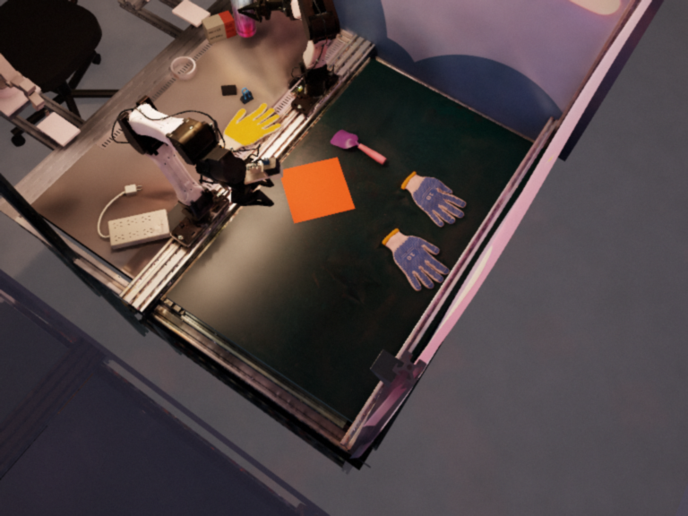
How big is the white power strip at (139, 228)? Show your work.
Actual size ≈ 17.5 cm
Edges: (109, 235), (168, 222)
Size in the image = √((168 - 109)² + (235 - 222)²) = 60 px
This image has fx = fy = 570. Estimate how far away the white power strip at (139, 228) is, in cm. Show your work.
Distance from the camera = focal length · actual size / size in the image = 570 · 17.5 / 60 = 166.2 cm
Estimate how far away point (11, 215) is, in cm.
174.3
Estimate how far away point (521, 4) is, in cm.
161.3
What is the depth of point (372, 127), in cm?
192.9
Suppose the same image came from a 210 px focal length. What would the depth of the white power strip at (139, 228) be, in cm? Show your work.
Distance from the camera = focal length · actual size / size in the image = 210 · 17.5 / 60 = 61.2 cm
